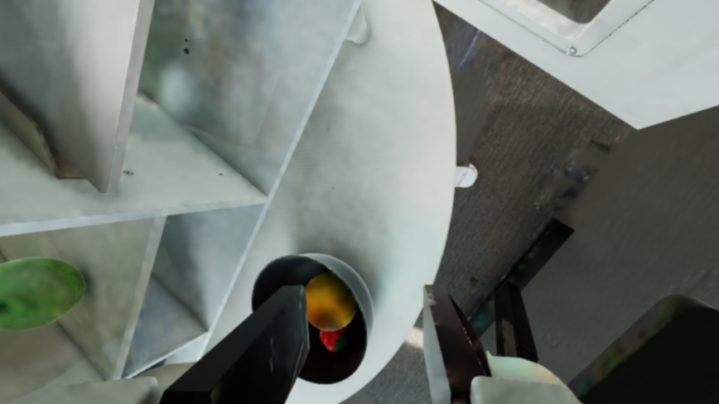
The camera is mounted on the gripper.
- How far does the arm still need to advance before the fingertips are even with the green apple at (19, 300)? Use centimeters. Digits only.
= 13
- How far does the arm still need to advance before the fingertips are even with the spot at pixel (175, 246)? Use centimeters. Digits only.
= 30
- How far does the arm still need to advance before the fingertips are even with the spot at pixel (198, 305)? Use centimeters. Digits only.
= 29
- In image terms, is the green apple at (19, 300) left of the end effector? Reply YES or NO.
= YES
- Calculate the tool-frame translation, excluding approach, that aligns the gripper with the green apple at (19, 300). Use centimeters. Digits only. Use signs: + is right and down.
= (-30, 7)
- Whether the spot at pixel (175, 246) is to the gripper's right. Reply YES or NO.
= NO
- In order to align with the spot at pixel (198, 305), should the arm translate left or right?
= left
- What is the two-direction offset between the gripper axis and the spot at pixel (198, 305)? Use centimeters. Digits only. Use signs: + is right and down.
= (-28, 16)
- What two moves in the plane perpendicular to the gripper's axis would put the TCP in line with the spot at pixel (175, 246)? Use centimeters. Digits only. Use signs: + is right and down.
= (-31, 7)
